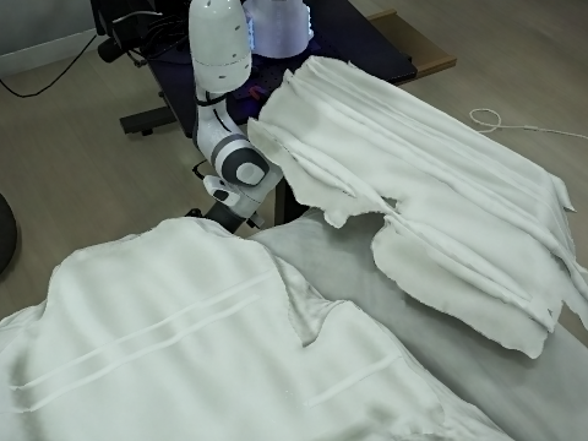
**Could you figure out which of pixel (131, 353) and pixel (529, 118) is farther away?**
I think pixel (529, 118).

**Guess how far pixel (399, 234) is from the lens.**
Estimated at 1.21 m.

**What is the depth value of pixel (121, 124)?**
About 2.60 m.

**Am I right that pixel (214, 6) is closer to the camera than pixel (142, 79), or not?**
Yes.

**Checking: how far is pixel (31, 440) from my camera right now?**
1.02 m, roughly.

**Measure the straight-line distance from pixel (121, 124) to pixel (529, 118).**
Around 1.61 m.

